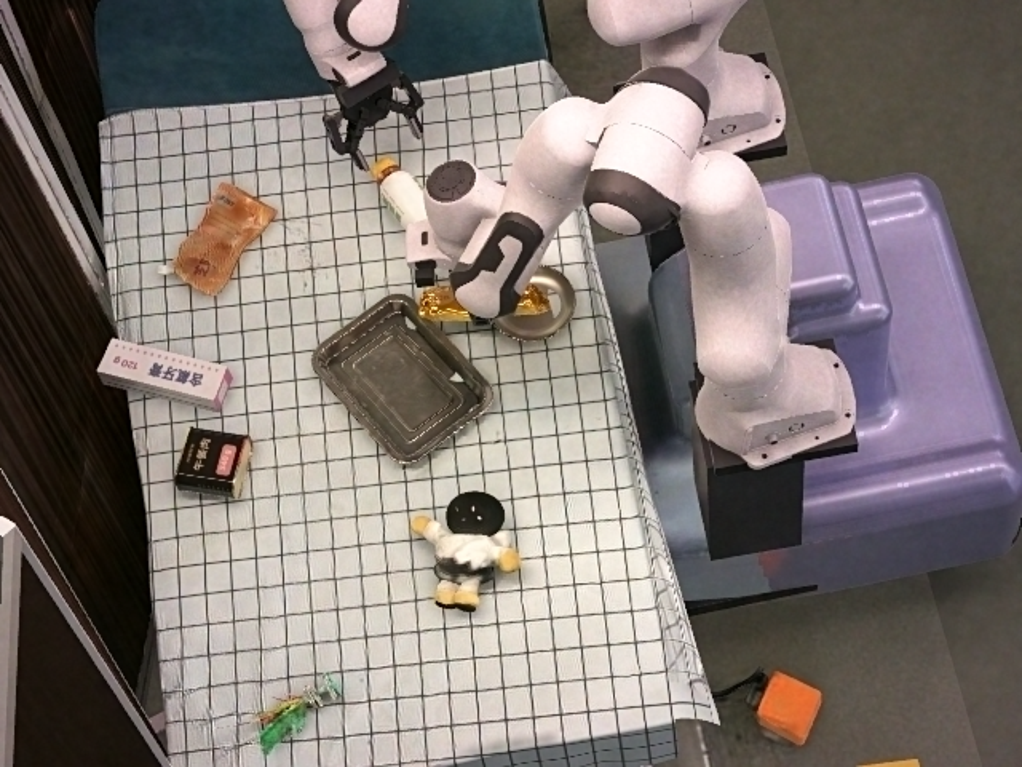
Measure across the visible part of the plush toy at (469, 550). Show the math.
Actual size ≈ 10.9 cm
Edge pixels: (436, 562), (510, 538)
Size in the image = √((510 - 436)² + (562 - 538)²) = 78 px
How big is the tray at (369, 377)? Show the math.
Actual size ≈ 18.1 cm
Edge pixels: (355, 418), (448, 337)
Size in the image = √((448 - 355)² + (418 - 337)²) = 123 px
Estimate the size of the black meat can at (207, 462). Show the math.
Actual size ≈ 9.8 cm
Edge pixels: (180, 458), (247, 468)
Size in the image = √((247 - 180)² + (468 - 458)²) = 68 px
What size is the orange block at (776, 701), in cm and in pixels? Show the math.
Actual size ≈ 11.9 cm
Edge pixels: (749, 688), (813, 720)
Size in the image = √((813 - 749)² + (720 - 688)²) = 72 px
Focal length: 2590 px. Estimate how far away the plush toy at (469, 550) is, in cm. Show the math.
Depth = focal length · actual size / size in the image = 2590 · 10.9 / 78 = 361.9 cm
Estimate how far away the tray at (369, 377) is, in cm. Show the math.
Depth = focal length · actual size / size in the image = 2590 · 18.1 / 123 = 381.1 cm
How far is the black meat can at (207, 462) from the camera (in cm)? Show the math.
Depth = focal length · actual size / size in the image = 2590 · 9.8 / 68 = 373.3 cm
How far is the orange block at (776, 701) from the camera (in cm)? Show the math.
Depth = focal length · actual size / size in the image = 2590 · 11.9 / 72 = 428.1 cm
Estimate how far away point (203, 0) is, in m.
4.10
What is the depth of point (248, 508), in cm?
368.2
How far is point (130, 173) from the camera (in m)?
3.95
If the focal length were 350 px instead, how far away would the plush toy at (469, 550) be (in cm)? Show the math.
Depth = focal length · actual size / size in the image = 350 · 10.9 / 78 = 48.9 cm
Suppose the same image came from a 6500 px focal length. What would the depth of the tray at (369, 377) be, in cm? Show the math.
Depth = focal length · actual size / size in the image = 6500 · 18.1 / 123 = 956.5 cm
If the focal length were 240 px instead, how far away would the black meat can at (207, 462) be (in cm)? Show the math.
Depth = focal length · actual size / size in the image = 240 · 9.8 / 68 = 34.6 cm
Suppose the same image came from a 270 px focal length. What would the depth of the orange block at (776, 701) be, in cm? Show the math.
Depth = focal length · actual size / size in the image = 270 · 11.9 / 72 = 44.6 cm
